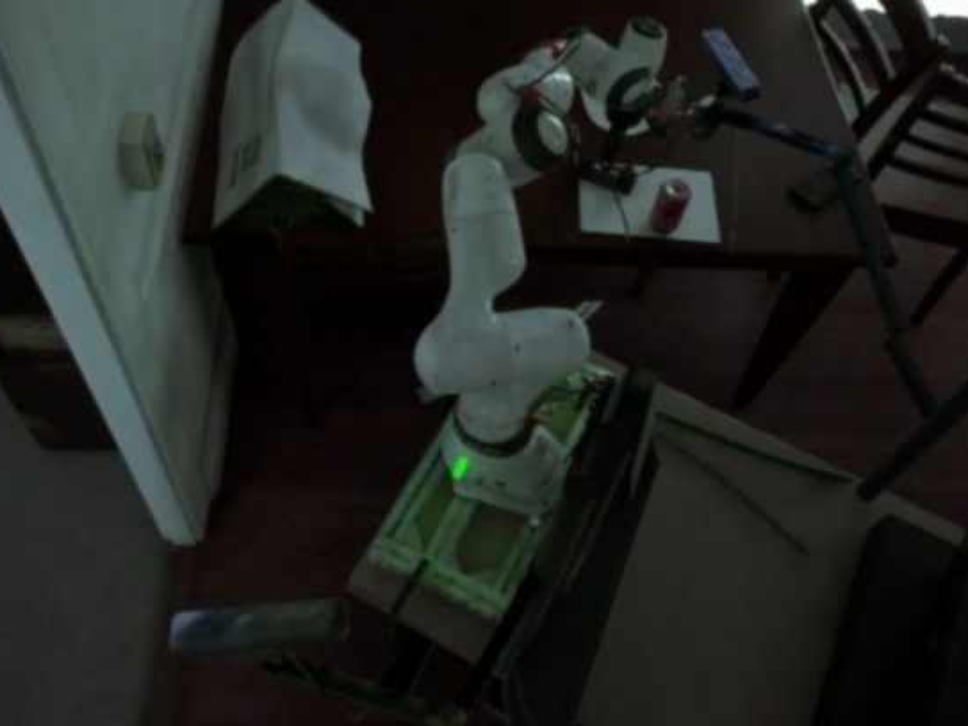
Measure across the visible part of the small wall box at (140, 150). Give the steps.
True size ~ 13.7 cm
Edges: (131, 112), (151, 192)
Apparent size = sqrt((151 - 131)**2 + (192 - 112)**2) = 82 px
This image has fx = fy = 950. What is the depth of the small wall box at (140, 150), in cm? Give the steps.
Depth = focal length * true size / apparent size = 950 * 13.7 / 82 = 158.7 cm
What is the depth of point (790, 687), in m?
1.49
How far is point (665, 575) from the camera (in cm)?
158.1
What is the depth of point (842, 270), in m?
2.11
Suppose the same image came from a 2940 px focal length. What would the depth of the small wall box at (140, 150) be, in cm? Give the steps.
Depth = focal length * true size / apparent size = 2940 * 13.7 / 82 = 491.2 cm
